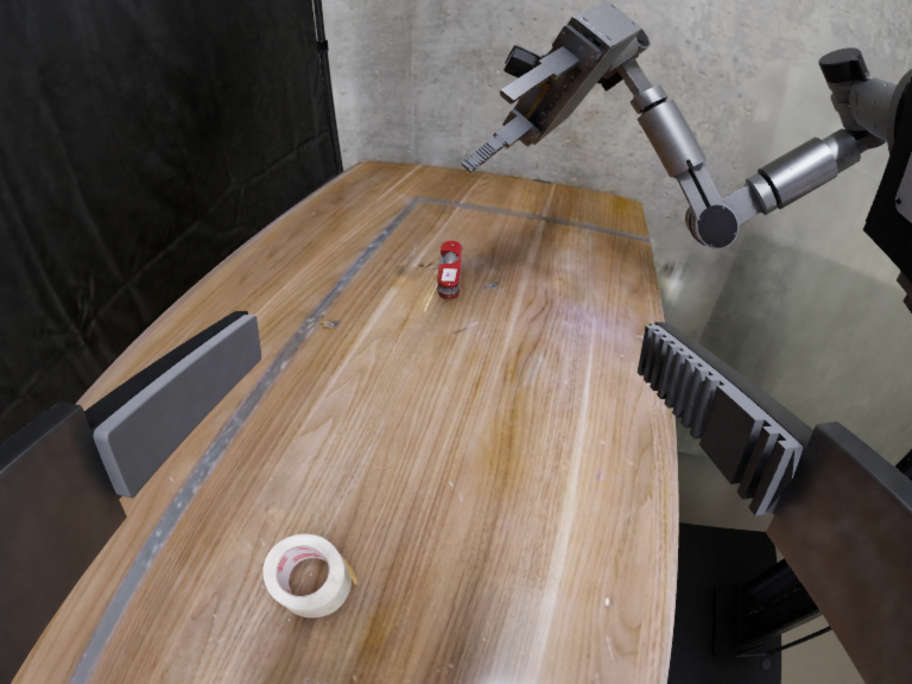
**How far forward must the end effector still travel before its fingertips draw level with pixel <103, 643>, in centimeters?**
2.2 cm along the approach axis.

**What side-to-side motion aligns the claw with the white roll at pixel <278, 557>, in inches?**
That's 5.5 in to the left.

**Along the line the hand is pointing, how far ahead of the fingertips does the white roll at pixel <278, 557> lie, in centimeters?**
Estimated 12.1 cm.

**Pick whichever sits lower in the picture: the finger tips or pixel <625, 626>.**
Pixel <625, 626> is lower in the picture.

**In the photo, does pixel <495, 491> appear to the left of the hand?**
Nope

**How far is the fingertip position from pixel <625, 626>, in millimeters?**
I estimate 325 mm.

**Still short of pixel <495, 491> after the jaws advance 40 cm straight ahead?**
Nope

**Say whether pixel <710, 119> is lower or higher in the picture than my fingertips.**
In the picture, pixel <710, 119> appears higher than the fingertips.

